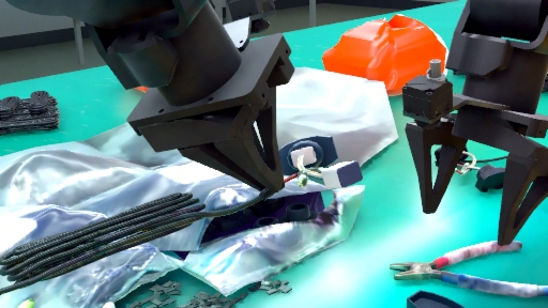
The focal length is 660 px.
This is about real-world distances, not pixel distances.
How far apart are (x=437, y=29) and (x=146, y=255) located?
1.686 metres

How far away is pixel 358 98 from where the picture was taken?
48.12 inches

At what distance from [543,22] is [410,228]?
33.9cm

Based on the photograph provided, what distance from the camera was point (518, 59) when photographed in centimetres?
47.5

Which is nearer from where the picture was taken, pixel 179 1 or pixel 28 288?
pixel 179 1

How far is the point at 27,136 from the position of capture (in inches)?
43.97

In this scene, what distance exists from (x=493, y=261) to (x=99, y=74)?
1.150 meters

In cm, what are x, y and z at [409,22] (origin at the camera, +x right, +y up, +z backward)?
(28.0, 27.1, -135.7)

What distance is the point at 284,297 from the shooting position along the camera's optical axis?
0.618 meters

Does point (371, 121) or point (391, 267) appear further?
point (371, 121)

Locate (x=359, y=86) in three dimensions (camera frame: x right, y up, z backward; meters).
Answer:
(0.163, 0.131, -1.259)

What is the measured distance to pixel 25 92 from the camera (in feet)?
4.650

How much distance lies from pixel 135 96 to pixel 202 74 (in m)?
1.001

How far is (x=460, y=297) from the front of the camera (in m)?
0.611

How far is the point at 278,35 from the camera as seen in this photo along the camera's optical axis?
0.416 m

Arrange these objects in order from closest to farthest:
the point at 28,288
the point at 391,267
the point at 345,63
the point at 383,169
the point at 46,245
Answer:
the point at 46,245 < the point at 28,288 < the point at 391,267 < the point at 383,169 < the point at 345,63

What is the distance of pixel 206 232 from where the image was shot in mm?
726
